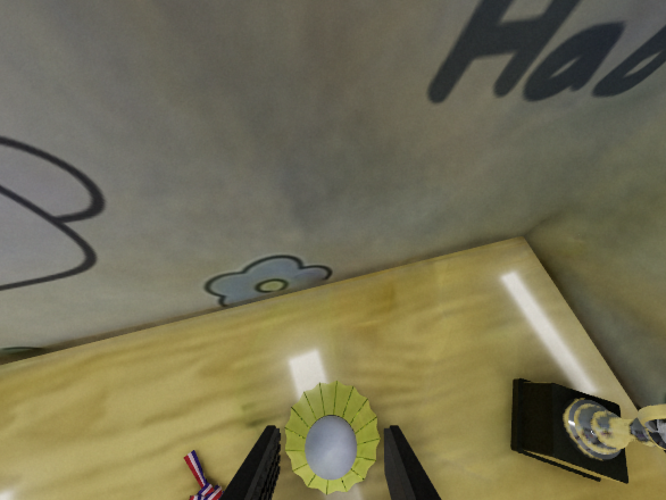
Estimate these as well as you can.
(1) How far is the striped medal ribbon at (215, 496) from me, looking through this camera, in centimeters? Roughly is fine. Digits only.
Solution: 18
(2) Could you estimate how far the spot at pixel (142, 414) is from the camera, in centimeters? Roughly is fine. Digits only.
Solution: 21
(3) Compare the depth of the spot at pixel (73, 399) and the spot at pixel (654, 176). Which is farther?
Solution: spot at pixel (73, 399)
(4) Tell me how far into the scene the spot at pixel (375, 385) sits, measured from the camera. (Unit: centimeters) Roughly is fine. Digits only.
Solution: 22
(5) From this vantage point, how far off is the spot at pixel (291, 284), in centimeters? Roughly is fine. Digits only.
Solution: 24
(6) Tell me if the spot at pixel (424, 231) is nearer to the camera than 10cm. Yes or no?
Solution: No.
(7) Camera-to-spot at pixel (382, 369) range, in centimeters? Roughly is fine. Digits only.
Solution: 22
